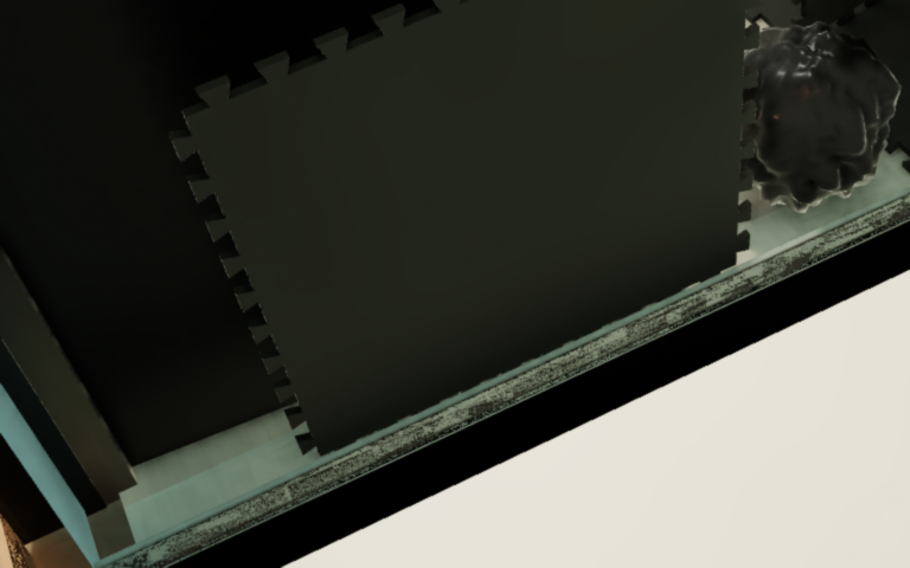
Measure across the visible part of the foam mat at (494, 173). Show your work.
Real span ≈ 57.9 cm
Edge pixels: (247, 276), (756, 65)
Apparent span = √((756 - 247)² + (276 - 65)²) = 551 px
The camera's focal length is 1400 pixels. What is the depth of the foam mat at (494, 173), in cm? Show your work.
Distance = focal length · real span / apparent span = 1400 · 57.9 / 551 = 147.1 cm
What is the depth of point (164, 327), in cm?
156.3
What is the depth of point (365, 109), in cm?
129.3
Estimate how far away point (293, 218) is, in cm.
135.2
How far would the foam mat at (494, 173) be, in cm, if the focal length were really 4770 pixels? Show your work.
Distance = focal length · real span / apparent span = 4770 · 57.9 / 551 = 501.2 cm
